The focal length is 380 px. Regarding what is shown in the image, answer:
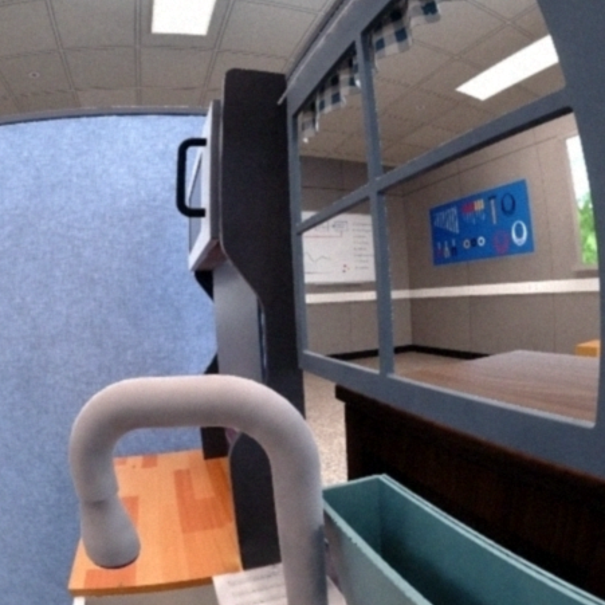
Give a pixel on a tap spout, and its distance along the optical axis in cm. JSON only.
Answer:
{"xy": [113, 407], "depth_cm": 16.3}

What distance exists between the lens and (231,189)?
33.9cm

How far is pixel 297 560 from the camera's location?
0.174 metres

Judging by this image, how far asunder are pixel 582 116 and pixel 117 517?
0.901 ft

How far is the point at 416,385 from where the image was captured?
0.617ft

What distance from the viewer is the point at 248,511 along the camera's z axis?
33.8 cm

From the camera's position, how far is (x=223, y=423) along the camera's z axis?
0.563ft

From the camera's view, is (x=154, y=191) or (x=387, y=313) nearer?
(x=387, y=313)

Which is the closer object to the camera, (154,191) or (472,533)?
(472,533)

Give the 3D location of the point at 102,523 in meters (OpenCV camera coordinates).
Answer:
(-0.110, 0.118, 0.162)

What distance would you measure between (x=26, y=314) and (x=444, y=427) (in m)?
0.741

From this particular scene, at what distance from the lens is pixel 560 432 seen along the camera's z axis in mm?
106

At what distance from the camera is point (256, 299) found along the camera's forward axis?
1.177ft

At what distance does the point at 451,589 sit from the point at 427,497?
0.875ft

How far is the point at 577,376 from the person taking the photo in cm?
46.0

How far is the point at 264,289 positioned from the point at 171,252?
1.456 feet

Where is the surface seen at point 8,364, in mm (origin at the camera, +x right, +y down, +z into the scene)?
(-586, 117, 596)

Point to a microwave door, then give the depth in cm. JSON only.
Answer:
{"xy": [209, 150], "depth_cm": 34.8}

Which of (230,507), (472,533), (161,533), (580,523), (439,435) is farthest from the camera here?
(230,507)
